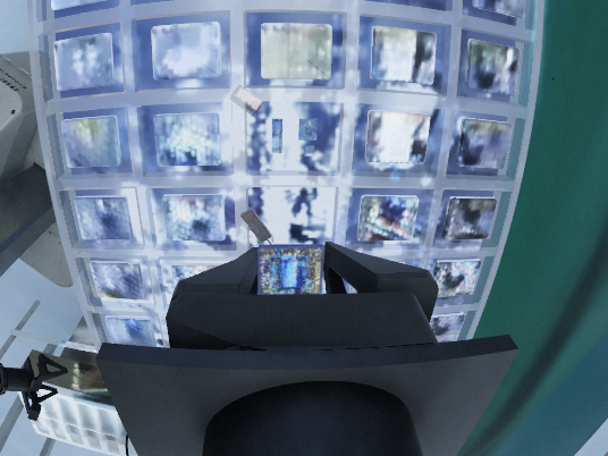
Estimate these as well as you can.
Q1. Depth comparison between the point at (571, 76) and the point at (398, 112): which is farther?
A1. Comparing the point at (398, 112) and the point at (571, 76), the more distant object is the point at (571, 76).

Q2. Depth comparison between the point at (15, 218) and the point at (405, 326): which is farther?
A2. Comparing the point at (405, 326) and the point at (15, 218), the more distant object is the point at (15, 218).

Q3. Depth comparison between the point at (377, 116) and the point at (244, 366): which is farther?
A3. Comparing the point at (244, 366) and the point at (377, 116), the more distant object is the point at (377, 116).

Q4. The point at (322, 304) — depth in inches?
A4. In camera coordinates, the point at (322, 304) has a depth of 4.0 in.

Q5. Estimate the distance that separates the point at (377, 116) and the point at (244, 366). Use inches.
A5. The 3D distance between the point at (377, 116) and the point at (244, 366) comes to 5.5 in.

